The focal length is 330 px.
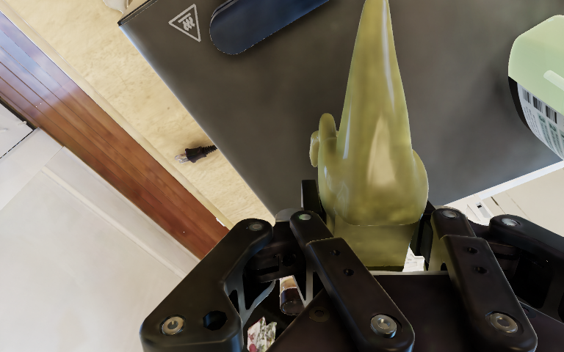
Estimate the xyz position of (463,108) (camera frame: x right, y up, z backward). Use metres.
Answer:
(0.105, 0.039, -0.190)

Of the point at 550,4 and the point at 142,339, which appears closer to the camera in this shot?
the point at 142,339

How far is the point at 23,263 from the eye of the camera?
1156mm

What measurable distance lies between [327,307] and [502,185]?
1.713ft

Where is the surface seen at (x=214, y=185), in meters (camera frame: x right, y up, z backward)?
(-0.099, -0.014, -0.485)

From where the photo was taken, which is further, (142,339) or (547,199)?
(547,199)

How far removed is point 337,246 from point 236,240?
0.113 ft

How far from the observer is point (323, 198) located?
13.3 cm

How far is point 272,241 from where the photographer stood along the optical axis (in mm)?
119

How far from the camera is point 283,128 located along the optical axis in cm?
19.6

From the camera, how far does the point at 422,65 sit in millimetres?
175

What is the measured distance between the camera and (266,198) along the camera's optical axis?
229 mm

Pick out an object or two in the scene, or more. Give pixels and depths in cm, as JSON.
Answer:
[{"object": "power cord", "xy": [199, 152], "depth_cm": 42.8}]

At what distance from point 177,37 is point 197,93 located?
3.0 cm

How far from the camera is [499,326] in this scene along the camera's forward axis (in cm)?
6.9

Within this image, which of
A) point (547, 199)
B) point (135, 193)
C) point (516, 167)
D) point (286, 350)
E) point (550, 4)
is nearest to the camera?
point (286, 350)

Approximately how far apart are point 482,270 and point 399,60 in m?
0.121

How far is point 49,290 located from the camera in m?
1.192
